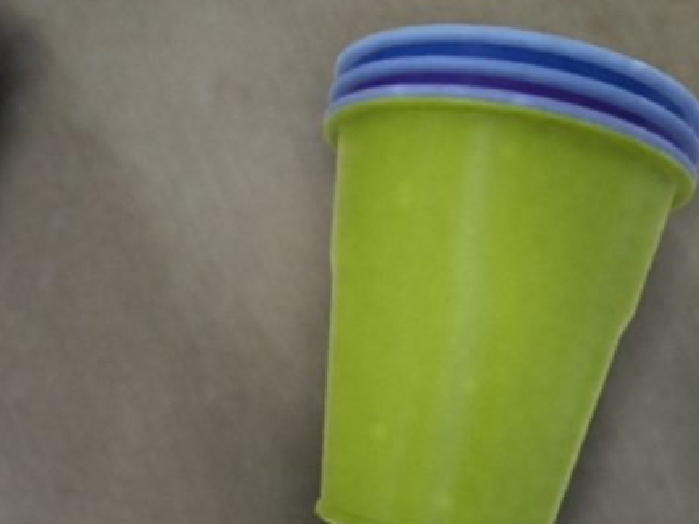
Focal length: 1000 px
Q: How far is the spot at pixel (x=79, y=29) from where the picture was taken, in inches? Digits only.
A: 9.1
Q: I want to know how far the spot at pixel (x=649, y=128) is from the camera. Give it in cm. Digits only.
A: 17.6
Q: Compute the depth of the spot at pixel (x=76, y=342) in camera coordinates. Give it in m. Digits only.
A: 0.213
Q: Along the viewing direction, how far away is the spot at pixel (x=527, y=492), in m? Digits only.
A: 0.174
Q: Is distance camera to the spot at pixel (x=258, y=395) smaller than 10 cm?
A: no
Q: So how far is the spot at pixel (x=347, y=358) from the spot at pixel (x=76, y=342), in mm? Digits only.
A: 65
